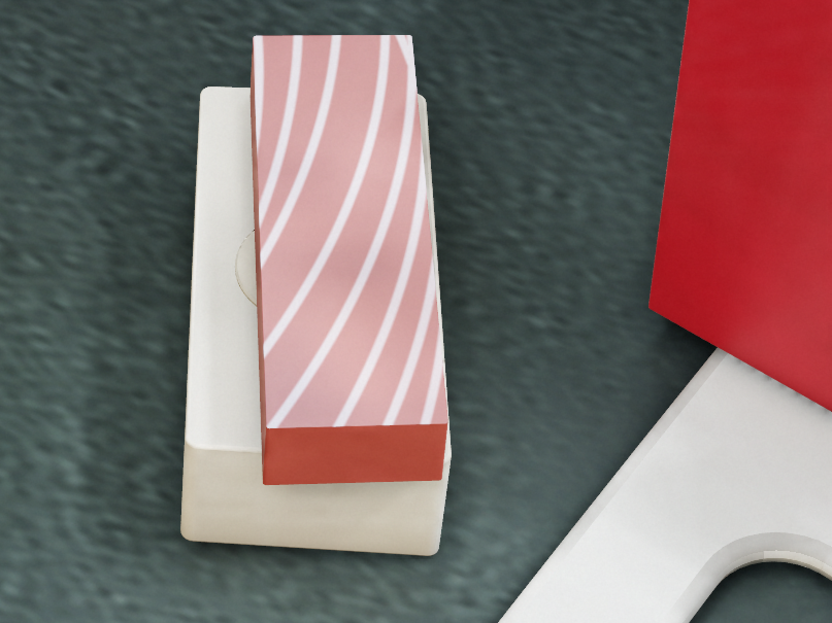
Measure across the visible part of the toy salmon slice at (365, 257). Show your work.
True span: about 2.5 cm
Opposite edges: (255, 261), (432, 255)
Apparent span = sqrt((432 - 255)^2 + (261 - 255)^2) = 177 px
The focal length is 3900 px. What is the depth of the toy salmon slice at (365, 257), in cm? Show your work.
Distance from the camera = focal length * true span / apparent span = 3900 * 2.5 / 177 = 55.1 cm
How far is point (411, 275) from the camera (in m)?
0.55
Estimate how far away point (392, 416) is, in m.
0.53
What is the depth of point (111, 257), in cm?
59.4
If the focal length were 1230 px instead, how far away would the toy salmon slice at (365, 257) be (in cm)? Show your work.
Distance from the camera = focal length * true span / apparent span = 1230 * 2.5 / 177 = 17.4 cm
